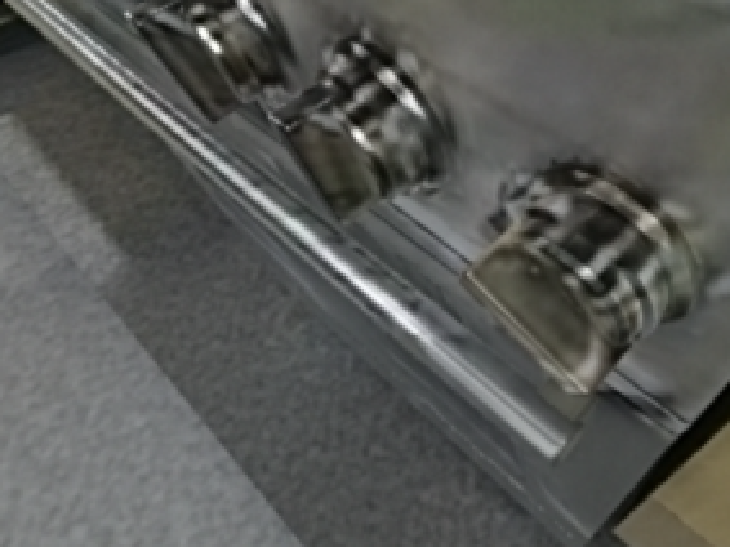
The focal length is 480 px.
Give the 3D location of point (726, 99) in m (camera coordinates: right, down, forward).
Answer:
(0.055, -0.027, 0.062)

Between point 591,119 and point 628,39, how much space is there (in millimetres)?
19

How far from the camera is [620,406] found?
0.594ft

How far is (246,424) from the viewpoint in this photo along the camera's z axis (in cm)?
104.6

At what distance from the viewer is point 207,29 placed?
0.196m

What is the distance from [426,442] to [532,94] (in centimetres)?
87.7

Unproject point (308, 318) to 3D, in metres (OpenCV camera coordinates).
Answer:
(-0.081, 0.111, 1.151)

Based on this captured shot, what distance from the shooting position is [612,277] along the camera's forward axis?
0.089 meters

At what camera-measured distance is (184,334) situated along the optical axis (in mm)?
1233

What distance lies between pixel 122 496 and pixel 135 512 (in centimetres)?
4.5

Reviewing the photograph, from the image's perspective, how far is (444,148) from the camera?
0.147m

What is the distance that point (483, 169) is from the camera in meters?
0.139

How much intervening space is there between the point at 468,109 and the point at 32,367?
4.551 feet

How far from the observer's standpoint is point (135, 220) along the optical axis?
4.953ft
